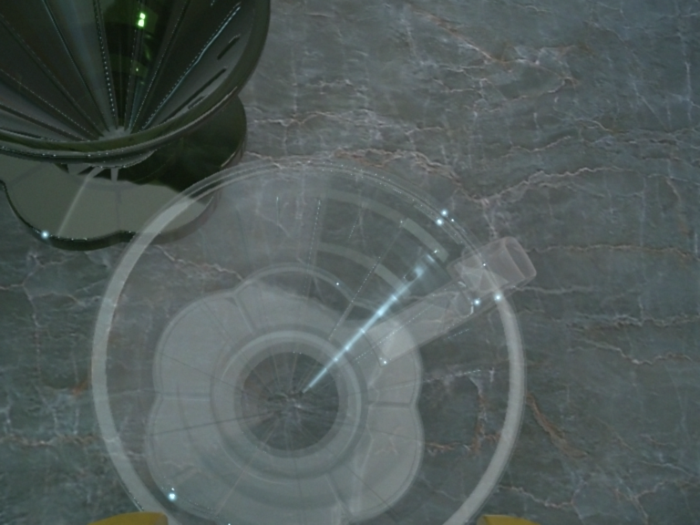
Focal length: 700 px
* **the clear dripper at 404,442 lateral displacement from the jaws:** Right by 2 centimeters
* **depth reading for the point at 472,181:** 29 centimeters
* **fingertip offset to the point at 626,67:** Right by 14 centimeters, then up by 2 centimeters, then forward by 27 centimeters
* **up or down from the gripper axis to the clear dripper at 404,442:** Down
